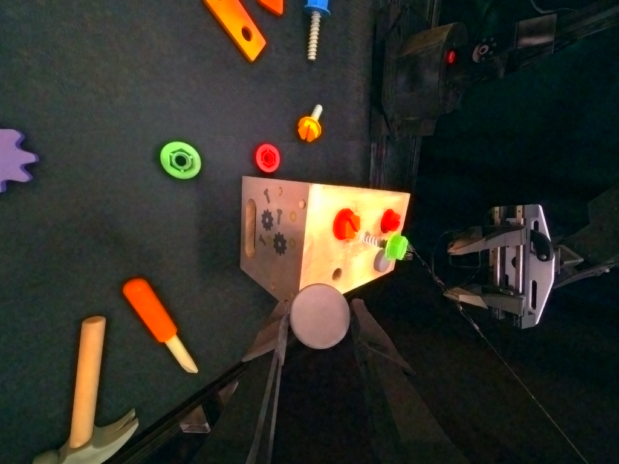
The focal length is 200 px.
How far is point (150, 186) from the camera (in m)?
0.20
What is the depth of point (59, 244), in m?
0.17
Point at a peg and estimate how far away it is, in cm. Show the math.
Pixel: (315, 320)
Edges: (288, 316), (350, 316)
Span in pixels = 350 − 288 = 62 px
Physical span ≈ 3.2 cm
Distance from the camera = focal length × physical span ÷ span in pixels = 200 × 3.2 ÷ 62 = 10.3 cm
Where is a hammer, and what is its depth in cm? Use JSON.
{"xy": [104, 440], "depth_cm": 21.0}
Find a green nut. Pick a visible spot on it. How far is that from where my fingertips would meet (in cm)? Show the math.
Where the fingertips would meet: at (318, 301), depth ≈ 11.6 cm
Green nut: at (182, 173), depth ≈ 20.2 cm
Forward = object depth − fingertip depth = 20.2 − 11.6 = 8.6 cm
Right of the fingertips ≈ -13.2 cm
Down from the fingertips ≈ -9.8 cm
Straight-line distance = √(forward² + right² + down²) = √(8.6² + (-13.2)² + (-9.8)²) = 18.6 cm
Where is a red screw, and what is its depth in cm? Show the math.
Pixel: (343, 227)
Edges: (346, 208), (346, 238)
Span in pixels = 238 − 208 = 30 px
Physical span ≈ 3.1 cm
Distance from the camera = focal length × physical span ÷ span in pixels = 200 × 3.1 ÷ 30 = 20.7 cm
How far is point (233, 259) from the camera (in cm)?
27.6
